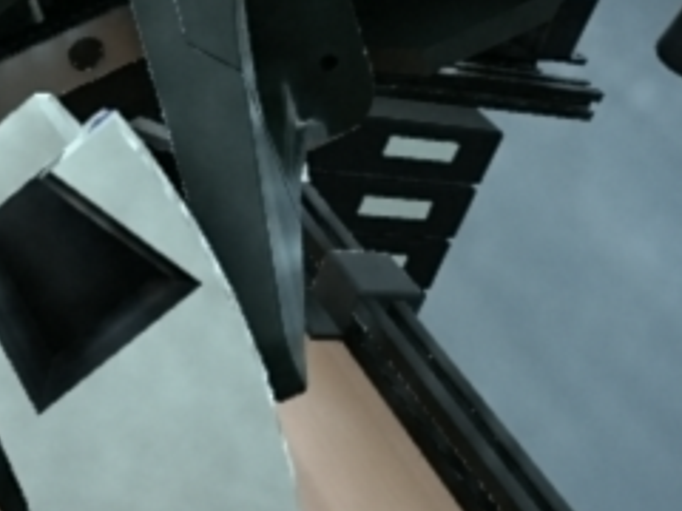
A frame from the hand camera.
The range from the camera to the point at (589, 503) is 194.5 cm.
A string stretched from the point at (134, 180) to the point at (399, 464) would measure 29.8 cm.
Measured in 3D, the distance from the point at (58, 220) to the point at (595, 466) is 198.0 cm.
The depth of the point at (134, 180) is 12.0 cm.
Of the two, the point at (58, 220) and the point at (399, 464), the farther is the point at (399, 464).
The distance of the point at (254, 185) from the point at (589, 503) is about 188.0 cm.
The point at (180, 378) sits 12.5 cm from the camera.
